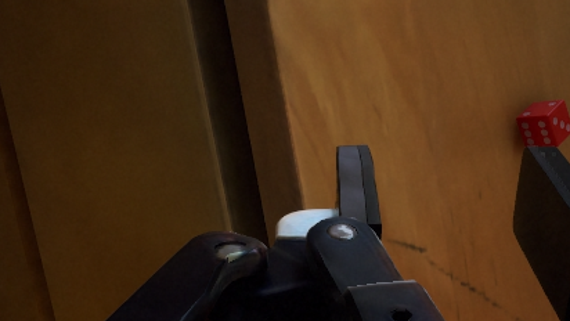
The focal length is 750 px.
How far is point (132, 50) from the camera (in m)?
0.302
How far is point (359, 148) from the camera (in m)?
0.162
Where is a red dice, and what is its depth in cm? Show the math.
Position in the image: (548, 122)
Endpoints: (520, 132), (569, 117)
Size in the image = √((569 - 520)² + (132 - 117)²) = 51 px
Actual size ≈ 2.0 cm
Distance = focal length × actual size / size in the image = 750 × 2.0 / 51 = 29.4 cm
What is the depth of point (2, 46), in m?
0.407
